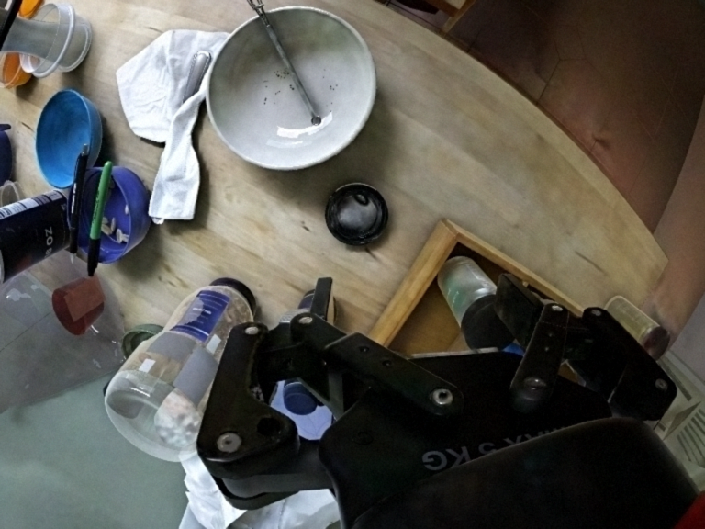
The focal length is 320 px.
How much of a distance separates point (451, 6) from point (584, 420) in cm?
40.6

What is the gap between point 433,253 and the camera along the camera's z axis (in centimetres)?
29.2

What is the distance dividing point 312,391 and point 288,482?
4.7 centimetres

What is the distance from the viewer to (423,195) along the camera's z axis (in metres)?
0.307

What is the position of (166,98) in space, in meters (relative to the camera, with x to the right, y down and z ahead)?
(-0.192, -0.171, 0.260)

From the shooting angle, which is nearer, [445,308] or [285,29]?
[285,29]

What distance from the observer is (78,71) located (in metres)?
0.242

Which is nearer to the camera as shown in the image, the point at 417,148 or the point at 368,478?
the point at 368,478

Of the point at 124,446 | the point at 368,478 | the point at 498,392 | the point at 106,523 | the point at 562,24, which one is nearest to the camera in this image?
the point at 368,478

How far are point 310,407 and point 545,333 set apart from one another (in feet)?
0.563

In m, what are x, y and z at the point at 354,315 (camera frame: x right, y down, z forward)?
(0.003, 0.057, 0.357)

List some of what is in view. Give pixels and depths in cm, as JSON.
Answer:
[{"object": "whisk", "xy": [301, 88], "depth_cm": 24.4}, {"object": "frosted round tub", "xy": [77, 30], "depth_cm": 19.5}, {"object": "blue bowl", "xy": [132, 190], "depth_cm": 27.0}, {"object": "white cloth", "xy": [146, 93], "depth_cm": 26.1}]

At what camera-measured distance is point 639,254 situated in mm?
326

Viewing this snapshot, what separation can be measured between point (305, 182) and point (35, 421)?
430 mm

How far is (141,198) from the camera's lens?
285 millimetres

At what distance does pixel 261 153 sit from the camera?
258 millimetres

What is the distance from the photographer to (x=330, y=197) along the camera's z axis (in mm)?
309

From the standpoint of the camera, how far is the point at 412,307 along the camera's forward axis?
29.4cm
